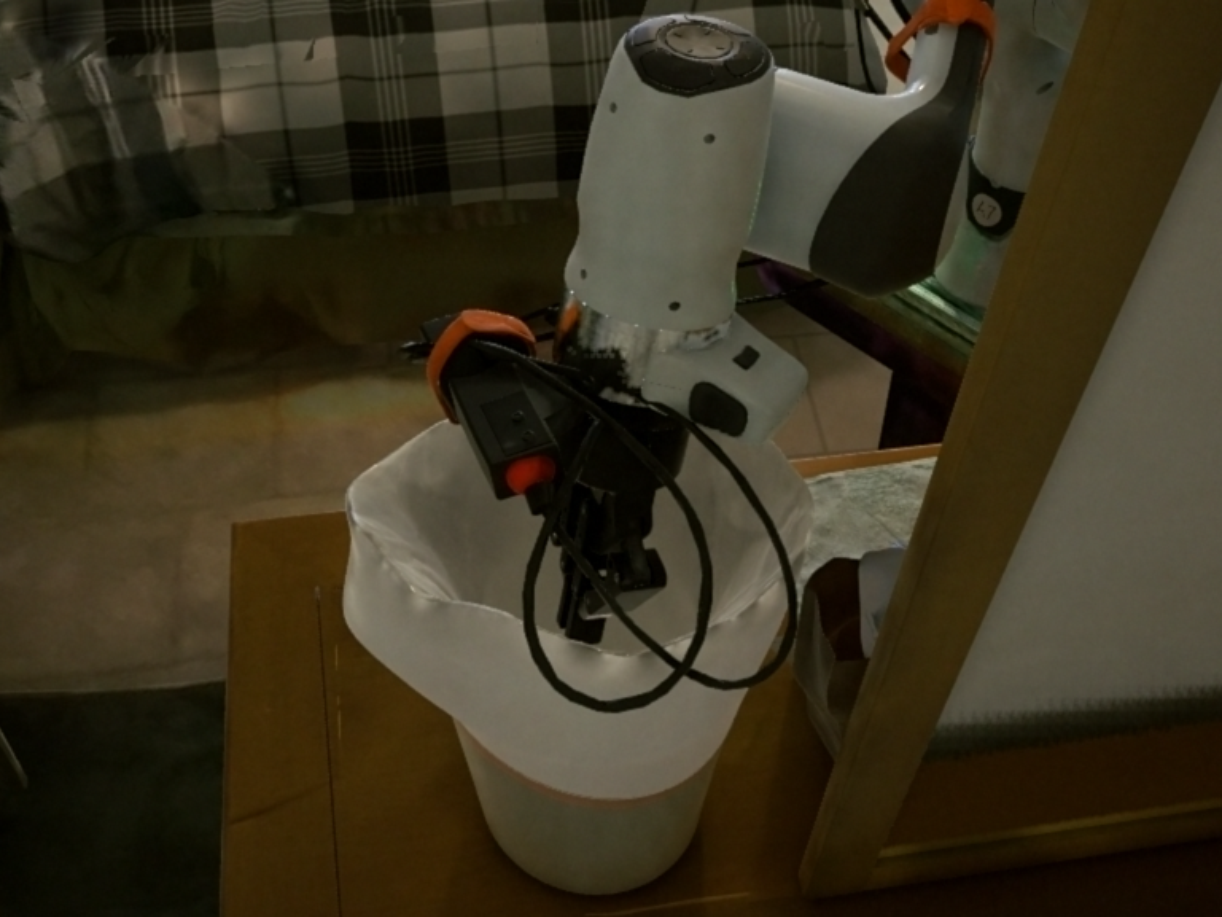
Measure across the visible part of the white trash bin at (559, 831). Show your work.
Physical size ≈ 14.5 cm
Opposite edges: (482, 805), (696, 826)
Size in the image = sqrt((696 - 482)^2 + (826 - 805)^2) = 215 px
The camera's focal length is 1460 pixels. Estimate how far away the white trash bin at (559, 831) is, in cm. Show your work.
Depth = focal length * physical size / size in the image = 1460 * 14.5 / 215 = 98.5 cm
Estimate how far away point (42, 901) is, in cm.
190.1
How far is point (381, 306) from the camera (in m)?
2.526
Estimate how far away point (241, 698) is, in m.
1.110
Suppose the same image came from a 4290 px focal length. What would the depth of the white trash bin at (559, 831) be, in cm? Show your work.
Depth = focal length * physical size / size in the image = 4290 * 14.5 / 215 = 289.3 cm
